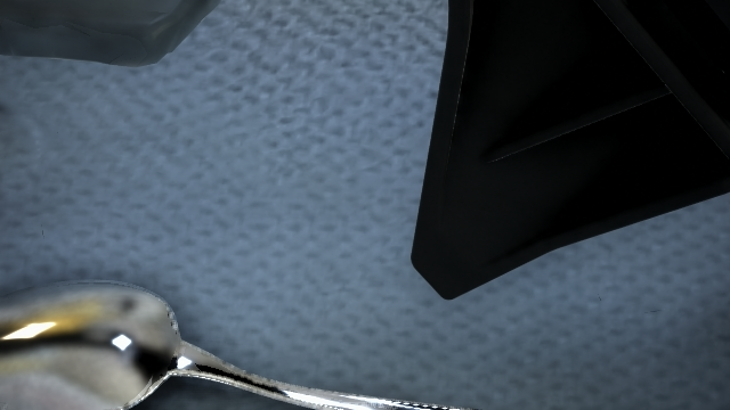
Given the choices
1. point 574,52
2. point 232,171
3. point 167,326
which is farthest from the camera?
point 232,171

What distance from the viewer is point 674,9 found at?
1.391ft

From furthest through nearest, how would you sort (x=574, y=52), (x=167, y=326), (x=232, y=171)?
(x=232, y=171), (x=167, y=326), (x=574, y=52)

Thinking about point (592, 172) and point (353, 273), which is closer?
point (592, 172)

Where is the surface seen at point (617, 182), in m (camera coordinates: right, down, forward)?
(0.049, -0.004, 0.460)

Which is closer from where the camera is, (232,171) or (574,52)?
(574,52)

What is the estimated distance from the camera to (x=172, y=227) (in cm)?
53.5

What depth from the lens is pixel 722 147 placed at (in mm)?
431

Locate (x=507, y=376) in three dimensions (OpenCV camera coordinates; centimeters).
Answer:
(3.0, 3.7, 51.2)

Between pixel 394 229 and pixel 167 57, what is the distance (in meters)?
0.072

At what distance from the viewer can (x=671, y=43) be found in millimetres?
428

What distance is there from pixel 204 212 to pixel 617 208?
118mm

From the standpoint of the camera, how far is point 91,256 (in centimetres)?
52.9

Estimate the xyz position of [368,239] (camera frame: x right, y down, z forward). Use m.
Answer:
(0.001, 0.008, 0.534)

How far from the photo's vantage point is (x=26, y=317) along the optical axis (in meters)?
0.509

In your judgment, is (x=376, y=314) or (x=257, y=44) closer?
(x=376, y=314)

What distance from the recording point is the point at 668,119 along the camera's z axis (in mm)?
450

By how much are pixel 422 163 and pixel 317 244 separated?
0.033 metres

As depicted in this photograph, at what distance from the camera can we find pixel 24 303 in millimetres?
513

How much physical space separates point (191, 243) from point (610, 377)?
98 millimetres

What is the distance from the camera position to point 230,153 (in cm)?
54.8

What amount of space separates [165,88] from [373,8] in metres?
0.054

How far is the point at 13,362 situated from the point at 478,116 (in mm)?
117
